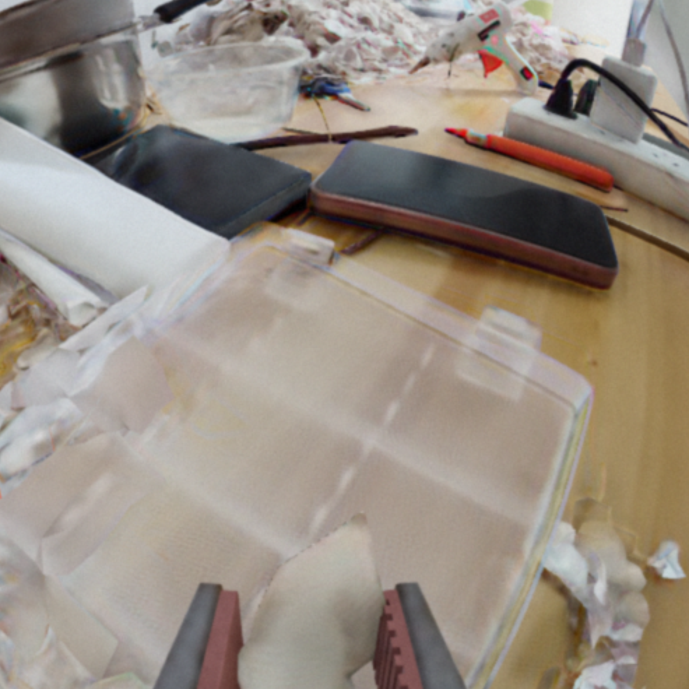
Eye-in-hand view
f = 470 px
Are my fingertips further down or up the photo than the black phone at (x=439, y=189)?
down
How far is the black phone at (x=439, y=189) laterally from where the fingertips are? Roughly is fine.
right: 7 cm
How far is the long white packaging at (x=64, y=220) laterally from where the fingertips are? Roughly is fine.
left: 11 cm
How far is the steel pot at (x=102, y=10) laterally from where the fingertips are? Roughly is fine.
left: 13 cm
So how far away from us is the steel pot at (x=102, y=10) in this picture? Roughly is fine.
about 22 cm
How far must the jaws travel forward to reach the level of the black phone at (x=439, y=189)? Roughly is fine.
about 18 cm
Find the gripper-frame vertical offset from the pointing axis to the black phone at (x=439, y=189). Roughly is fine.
up: 11 cm
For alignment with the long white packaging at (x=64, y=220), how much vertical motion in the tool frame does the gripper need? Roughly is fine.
up: 9 cm
